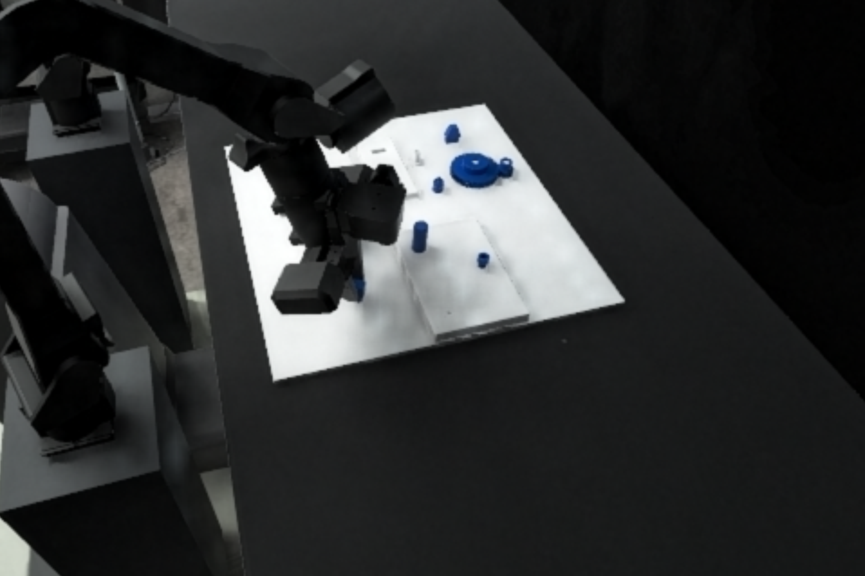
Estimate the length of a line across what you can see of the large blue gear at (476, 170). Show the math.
Physical span: about 6.2 cm
Opposite edges: (451, 165), (498, 176)
Span in the image = sqrt((498 - 451)^2 + (176 - 165)^2) = 48 px
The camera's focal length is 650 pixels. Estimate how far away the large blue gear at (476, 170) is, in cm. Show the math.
Distance from the camera = focal length * physical span / span in the image = 650 * 6.2 / 48 = 84.0 cm
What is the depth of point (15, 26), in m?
0.354
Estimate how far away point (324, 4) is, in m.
1.192
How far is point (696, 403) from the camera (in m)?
0.620
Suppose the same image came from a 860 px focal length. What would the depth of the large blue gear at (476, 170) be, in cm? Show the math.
Distance from the camera = focal length * physical span / span in the image = 860 * 6.2 / 48 = 111.1 cm
